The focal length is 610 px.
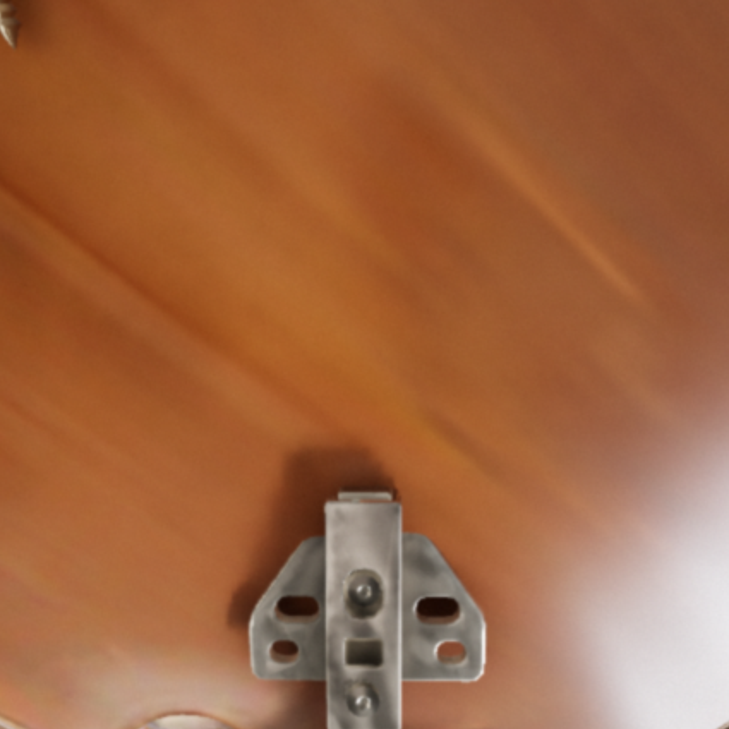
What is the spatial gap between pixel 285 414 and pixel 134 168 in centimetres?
5.6

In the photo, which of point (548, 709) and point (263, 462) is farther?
point (548, 709)

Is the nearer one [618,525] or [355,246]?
[355,246]

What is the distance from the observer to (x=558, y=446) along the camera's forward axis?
5.16 inches

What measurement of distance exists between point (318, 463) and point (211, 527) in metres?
0.030

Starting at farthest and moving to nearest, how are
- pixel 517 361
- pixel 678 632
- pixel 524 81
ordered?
pixel 678 632 → pixel 517 361 → pixel 524 81

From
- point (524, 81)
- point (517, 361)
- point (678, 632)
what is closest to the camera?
point (524, 81)

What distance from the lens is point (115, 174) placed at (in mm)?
112

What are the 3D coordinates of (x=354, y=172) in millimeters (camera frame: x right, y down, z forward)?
(-2, -35, 110)

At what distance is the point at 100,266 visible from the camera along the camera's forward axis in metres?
0.120

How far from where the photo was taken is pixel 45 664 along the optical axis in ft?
0.537

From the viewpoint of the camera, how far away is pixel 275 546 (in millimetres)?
145

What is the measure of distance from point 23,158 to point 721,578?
175 millimetres

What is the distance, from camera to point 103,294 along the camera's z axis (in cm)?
12.2

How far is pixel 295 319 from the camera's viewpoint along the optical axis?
12.2cm

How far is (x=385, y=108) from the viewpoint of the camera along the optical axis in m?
0.105

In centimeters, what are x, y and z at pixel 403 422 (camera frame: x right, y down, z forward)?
(0.9, 1.2, 13.0)

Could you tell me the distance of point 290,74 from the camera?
4.08 inches

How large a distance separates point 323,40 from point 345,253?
3.7cm

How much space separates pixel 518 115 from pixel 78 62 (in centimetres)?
7.7

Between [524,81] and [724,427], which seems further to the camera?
[724,427]

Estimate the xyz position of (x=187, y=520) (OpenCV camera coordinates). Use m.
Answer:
(-0.040, 0.035, 0.143)

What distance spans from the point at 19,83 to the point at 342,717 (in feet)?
0.458
